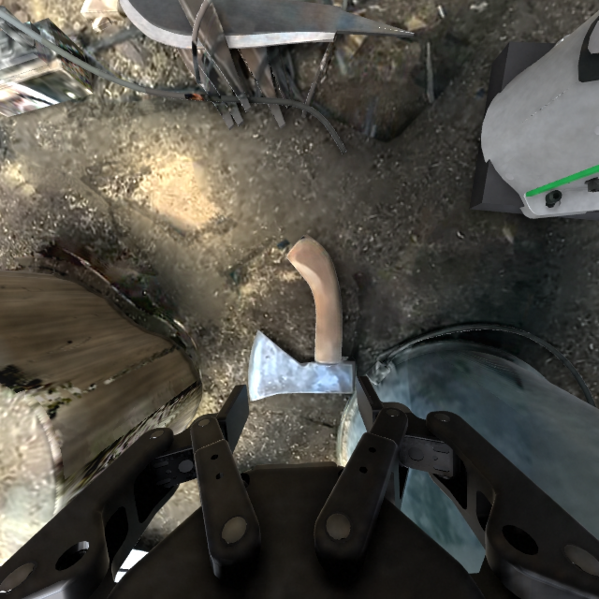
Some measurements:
Range to the loose cord at (197,69)? No need to be exact. Don't use digits.
twenty-six centimetres
distance from the surface at (532,442) to the grey cord at (157,93)? No need to be exact. Don't use digits.
forty-nine centimetres
Depth estimate for the grey cord at (157,93), please. No need to be exact. Don't use digits.
twenty-seven centimetres
Distance from the surface at (438,530) to the small hatchet at (284,376)? No need to be exact. Don't use digits.
nineteen centimetres
How far does the grey machete blade at (271,28) lie from the point of view of this shot? No need to be exact. Don't use digits.
twenty-seven centimetres
depth from camera for the surface at (532,442)
No need to be exact. Don't use digits.
sixteen centimetres
